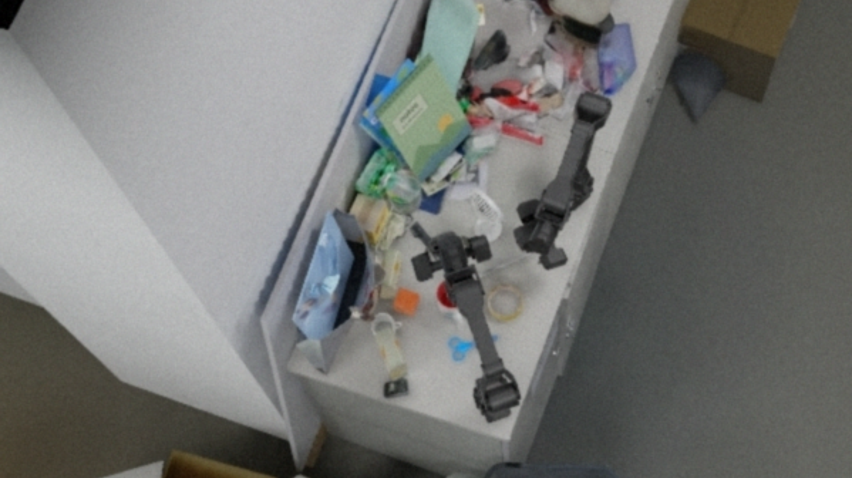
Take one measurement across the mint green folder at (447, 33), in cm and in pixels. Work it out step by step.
True size: about 13.4 cm
Endpoints: (425, 26), (473, 41)
Size in pixels = sqrt((473 - 425)^2 + (41 - 26)^2) = 50 px
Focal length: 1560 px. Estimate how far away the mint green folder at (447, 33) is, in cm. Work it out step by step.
Distance from the camera = focal length * true size / size in pixels = 1560 * 13.4 / 50 = 418.1 cm
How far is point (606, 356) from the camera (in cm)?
484.6
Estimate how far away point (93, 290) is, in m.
3.61
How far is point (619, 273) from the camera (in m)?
4.94
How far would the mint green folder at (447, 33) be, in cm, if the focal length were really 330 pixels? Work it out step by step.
Distance from the camera = focal length * true size / size in pixels = 330 * 13.4 / 50 = 88.4 cm
